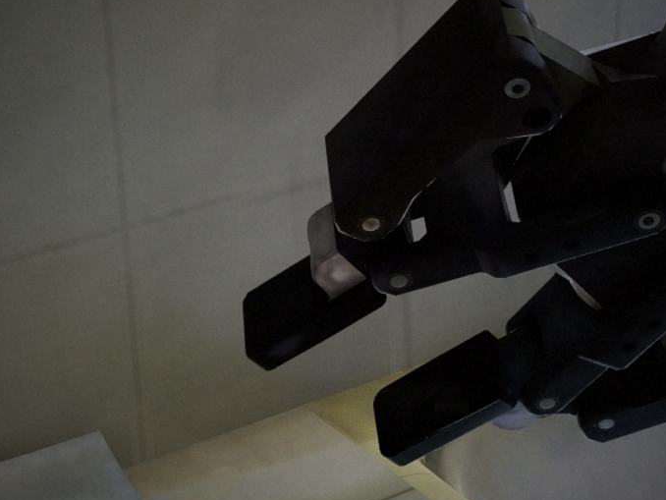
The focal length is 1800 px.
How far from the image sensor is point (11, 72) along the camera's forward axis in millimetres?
580

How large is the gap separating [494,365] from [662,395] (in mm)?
42

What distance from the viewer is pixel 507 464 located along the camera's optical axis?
73.3 centimetres

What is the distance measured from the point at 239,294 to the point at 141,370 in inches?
1.82

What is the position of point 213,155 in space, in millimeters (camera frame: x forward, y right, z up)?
(636, -42, 33)

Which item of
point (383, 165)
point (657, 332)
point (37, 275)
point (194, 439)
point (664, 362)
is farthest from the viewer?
point (194, 439)

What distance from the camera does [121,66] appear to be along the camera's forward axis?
603 mm

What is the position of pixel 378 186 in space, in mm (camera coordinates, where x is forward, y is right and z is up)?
(379, 10, 13)

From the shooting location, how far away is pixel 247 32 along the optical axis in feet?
2.059

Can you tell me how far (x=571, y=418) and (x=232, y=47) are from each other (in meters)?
0.231

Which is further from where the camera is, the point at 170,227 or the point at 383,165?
the point at 170,227

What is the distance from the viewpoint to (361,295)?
408 mm

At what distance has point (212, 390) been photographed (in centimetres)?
67.1

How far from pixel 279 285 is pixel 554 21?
31.6 cm

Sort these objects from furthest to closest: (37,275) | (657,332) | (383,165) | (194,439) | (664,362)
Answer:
1. (194,439)
2. (37,275)
3. (664,362)
4. (657,332)
5. (383,165)

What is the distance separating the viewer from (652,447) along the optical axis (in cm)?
77.5

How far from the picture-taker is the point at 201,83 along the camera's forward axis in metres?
0.623

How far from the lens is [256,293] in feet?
1.414

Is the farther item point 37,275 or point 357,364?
point 357,364

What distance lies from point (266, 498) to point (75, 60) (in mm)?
170

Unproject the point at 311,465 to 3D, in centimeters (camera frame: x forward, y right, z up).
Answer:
(65.9, -0.8, -7.9)

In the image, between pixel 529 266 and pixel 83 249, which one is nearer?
pixel 529 266

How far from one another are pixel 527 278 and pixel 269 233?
0.447 ft
